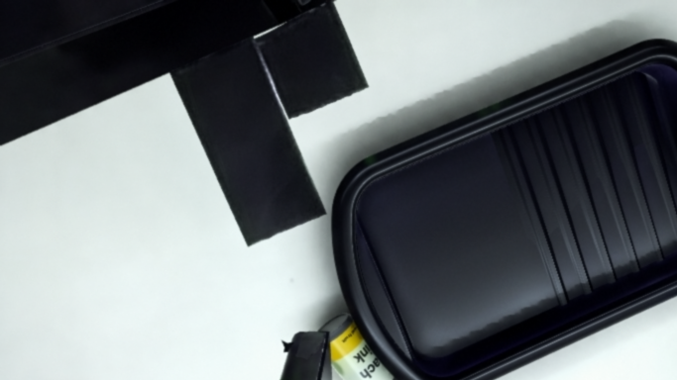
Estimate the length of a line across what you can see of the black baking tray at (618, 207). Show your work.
Real size: about 15.2 cm
Edge pixels: (492, 105), (594, 333)
Apparent size = sqrt((594 - 492)^2 + (333 - 105)^2) = 250 px
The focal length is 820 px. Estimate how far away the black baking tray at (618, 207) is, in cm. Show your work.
Depth = focal length * real size / apparent size = 820 * 15.2 / 250 = 49.9 cm
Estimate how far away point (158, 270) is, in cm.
47.4
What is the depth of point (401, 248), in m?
0.496
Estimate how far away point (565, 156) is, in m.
0.504
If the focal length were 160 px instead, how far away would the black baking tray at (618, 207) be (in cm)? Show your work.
Depth = focal length * real size / apparent size = 160 * 15.2 / 250 = 9.7 cm
